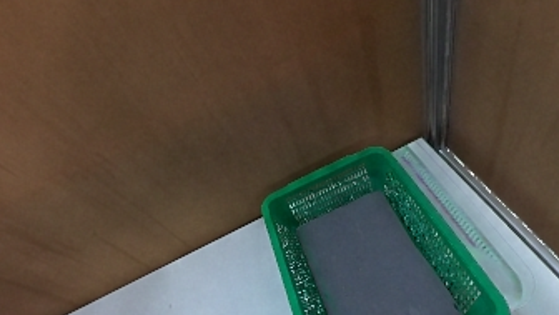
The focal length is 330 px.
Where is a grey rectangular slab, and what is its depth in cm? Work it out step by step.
Position in the image: (385, 310)
Opposite edges: (322, 300), (422, 254)
Span in the image = √((422 − 322)² + (300 − 254)²) = 110 px
True span ≈ 18.2 cm
Distance from the camera = focal length × true span / span in the image = 330 × 18.2 / 110 = 54.6 cm
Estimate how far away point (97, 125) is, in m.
0.473
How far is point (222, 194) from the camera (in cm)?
65.4
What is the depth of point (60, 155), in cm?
48.5
